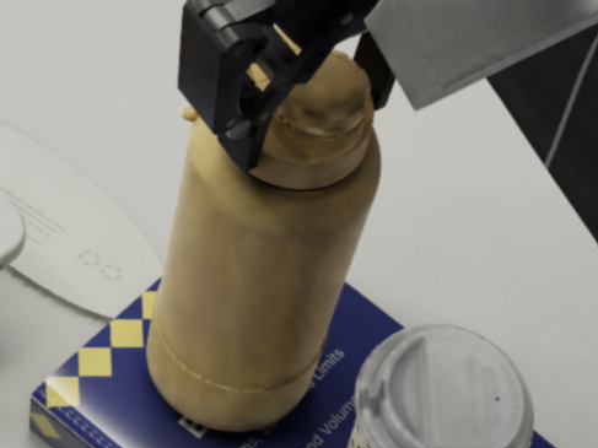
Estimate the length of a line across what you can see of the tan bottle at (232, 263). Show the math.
Physical size ≈ 8.8 cm
Endpoints: (167, 250), (342, 287)
Apparent size = sqrt((342 - 167)^2 + (287 - 250)^2) = 179 px
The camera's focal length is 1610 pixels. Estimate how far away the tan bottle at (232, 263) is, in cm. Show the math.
Distance from the camera = focal length * physical size / apparent size = 1610 * 8.8 / 179 = 79.2 cm
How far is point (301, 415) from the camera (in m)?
0.906
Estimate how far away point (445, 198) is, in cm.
106.6
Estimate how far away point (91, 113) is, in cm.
103.6
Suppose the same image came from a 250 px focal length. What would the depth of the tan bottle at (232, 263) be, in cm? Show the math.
Distance from the camera = focal length * physical size / apparent size = 250 * 8.8 / 179 = 12.3 cm
